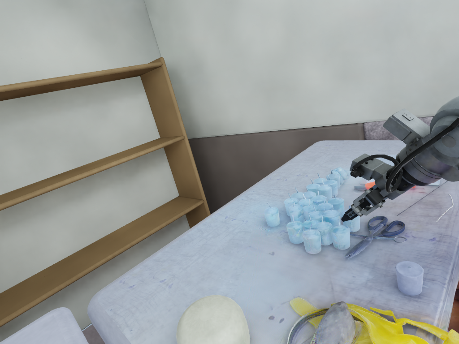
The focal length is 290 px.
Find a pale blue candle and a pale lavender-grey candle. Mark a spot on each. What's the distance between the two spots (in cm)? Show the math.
Pale blue candle: at (274, 220), depth ≈ 73.6 cm
Pale lavender-grey candle: at (405, 275), depth ≈ 45.1 cm
Offset across the image ≈ 16.5 cm
Depth offset = 73.6 - 45.1 = 28.5 cm
Distance = sqrt(offset across the image^2 + depth offset^2) = sqrt(16.5^2 + 28.5^2) = 32.9 cm
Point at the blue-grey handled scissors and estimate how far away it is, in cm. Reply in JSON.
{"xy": [365, 241], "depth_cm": 59.7}
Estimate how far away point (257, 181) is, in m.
1.806
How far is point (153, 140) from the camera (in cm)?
194.6
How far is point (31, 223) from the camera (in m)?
1.498
